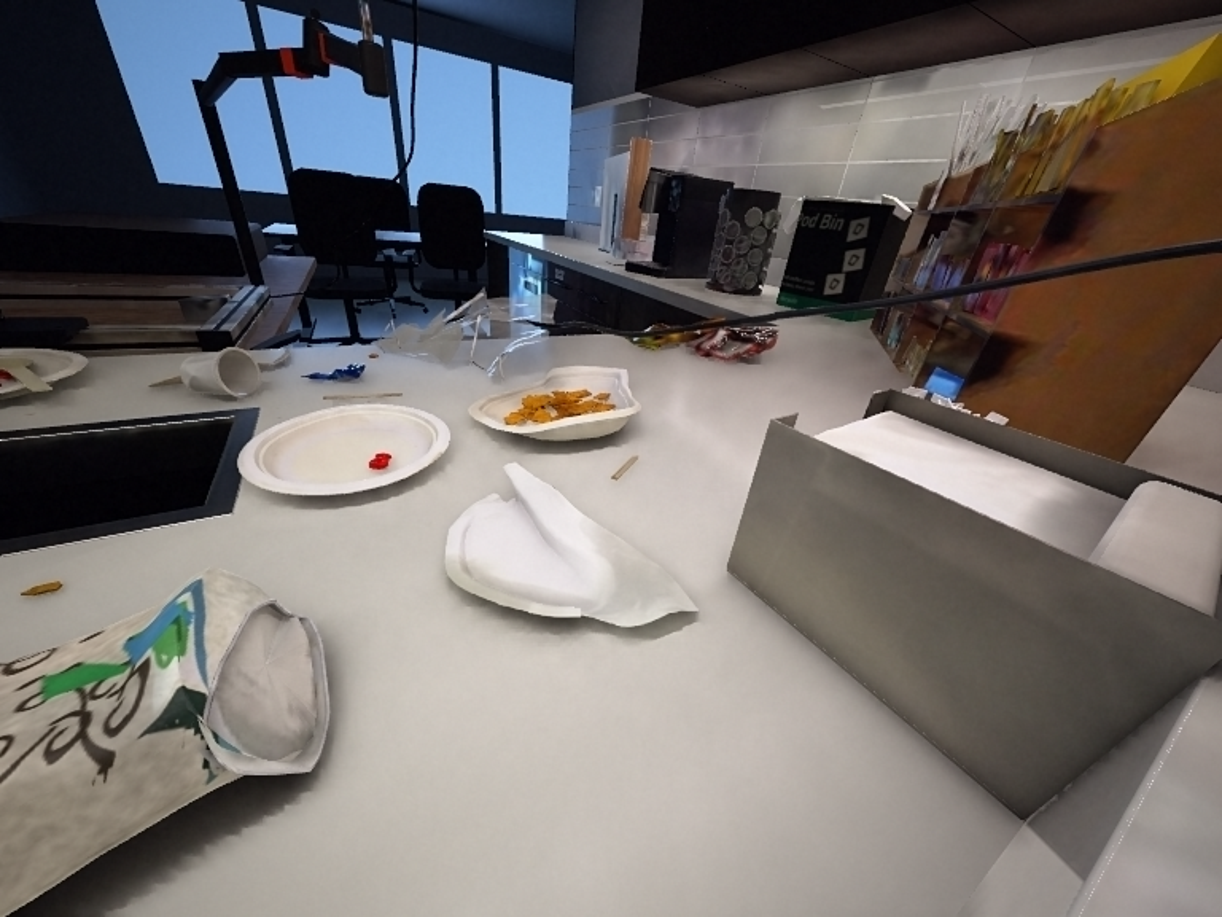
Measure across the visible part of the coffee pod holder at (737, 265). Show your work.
Real span ≈ 18.8 cm
Edge pixels: (714, 236), (773, 246)
Span in pixels = √((773 - 714)² + (246 - 236)²) = 60 px
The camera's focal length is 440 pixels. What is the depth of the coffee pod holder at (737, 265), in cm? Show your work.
Distance from the camera = focal length · real span / span in pixels = 440 · 18.8 / 60 = 137.9 cm
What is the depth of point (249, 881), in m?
0.145
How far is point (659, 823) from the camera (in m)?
0.170
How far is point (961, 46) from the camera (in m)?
1.056
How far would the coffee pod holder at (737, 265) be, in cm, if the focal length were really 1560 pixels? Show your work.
Distance from the camera = focal length · real span / span in pixels = 1560 · 18.8 / 60 = 488.8 cm
